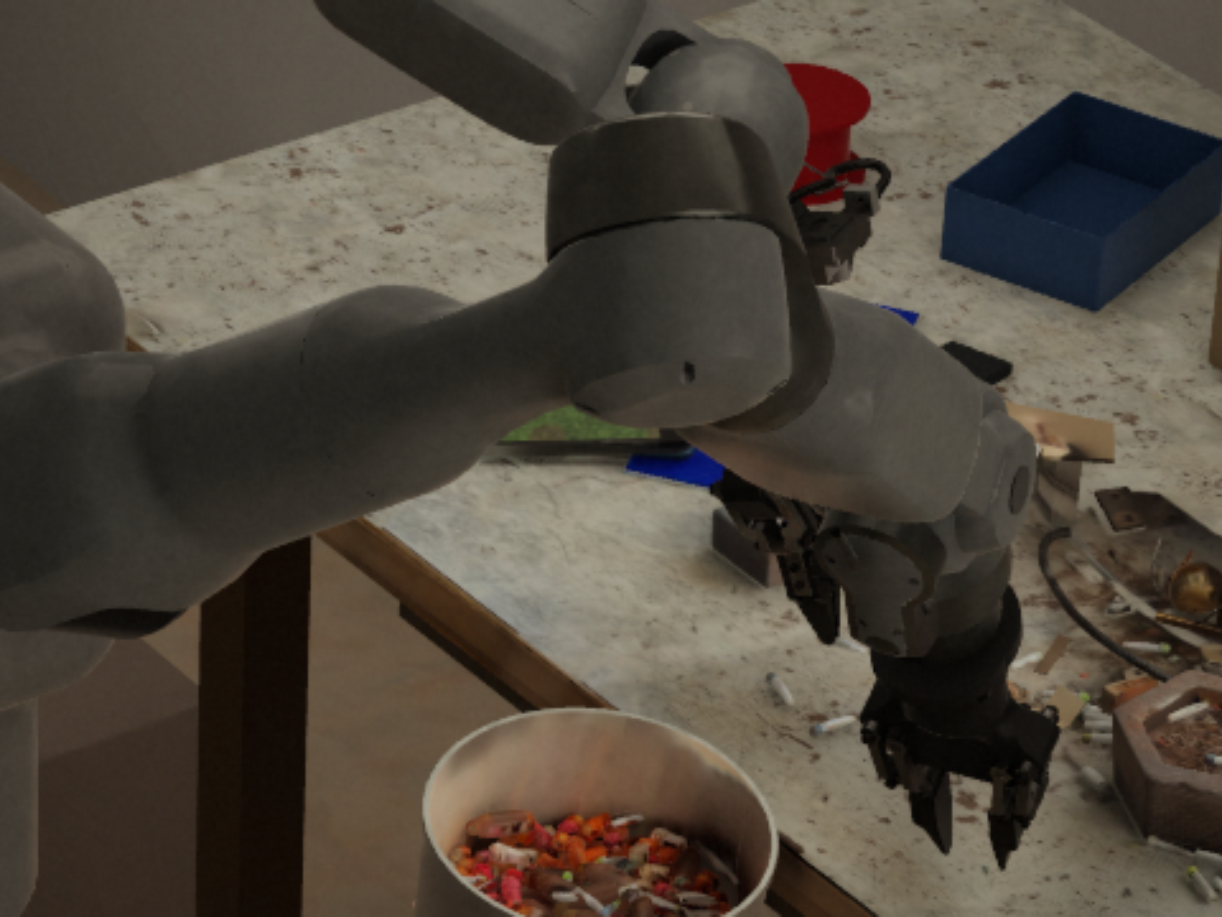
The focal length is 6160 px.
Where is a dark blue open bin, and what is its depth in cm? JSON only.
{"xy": [1121, 177], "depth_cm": 385.3}
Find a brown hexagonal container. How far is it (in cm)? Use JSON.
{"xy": [1190, 808], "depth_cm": 320.5}
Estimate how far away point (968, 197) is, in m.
3.73
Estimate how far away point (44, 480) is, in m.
2.55
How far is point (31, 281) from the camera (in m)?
2.67
